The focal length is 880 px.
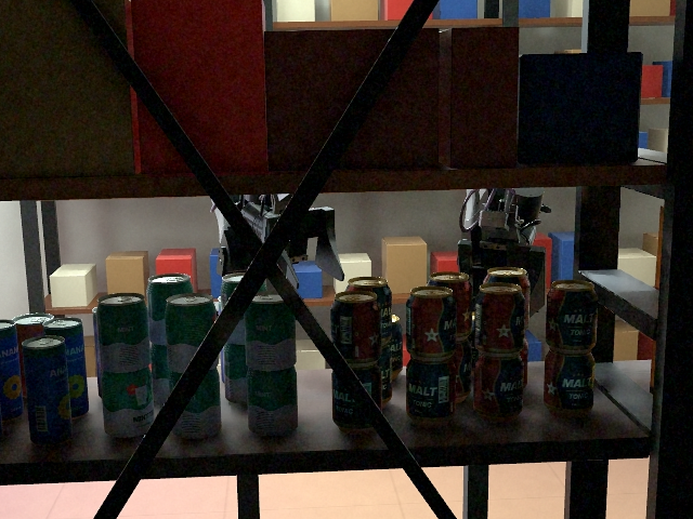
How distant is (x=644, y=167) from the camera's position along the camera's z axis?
3.436 feet

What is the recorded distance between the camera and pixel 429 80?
1027 mm

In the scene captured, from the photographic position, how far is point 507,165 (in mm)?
1045

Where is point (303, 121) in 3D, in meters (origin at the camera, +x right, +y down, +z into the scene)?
(-0.050, -0.161, 1.029)

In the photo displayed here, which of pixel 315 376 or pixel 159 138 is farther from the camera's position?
pixel 315 376

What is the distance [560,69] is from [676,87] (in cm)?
13.1

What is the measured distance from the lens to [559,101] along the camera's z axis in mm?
1061

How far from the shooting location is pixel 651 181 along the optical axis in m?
1.05

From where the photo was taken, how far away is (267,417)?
3.684 feet

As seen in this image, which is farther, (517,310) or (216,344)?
(517,310)

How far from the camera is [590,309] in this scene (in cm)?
114.6

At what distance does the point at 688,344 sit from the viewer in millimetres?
1070

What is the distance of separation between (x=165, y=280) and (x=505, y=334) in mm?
473

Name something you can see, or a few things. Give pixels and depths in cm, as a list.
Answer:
- green can (133, 344): 110.8 cm
- red blue can (509, 323): 113.4 cm

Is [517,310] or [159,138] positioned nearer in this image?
[159,138]

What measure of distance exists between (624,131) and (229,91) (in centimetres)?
47.2

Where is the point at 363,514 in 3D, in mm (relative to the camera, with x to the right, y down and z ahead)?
(57, 869, 3015)

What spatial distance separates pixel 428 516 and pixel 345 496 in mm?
314
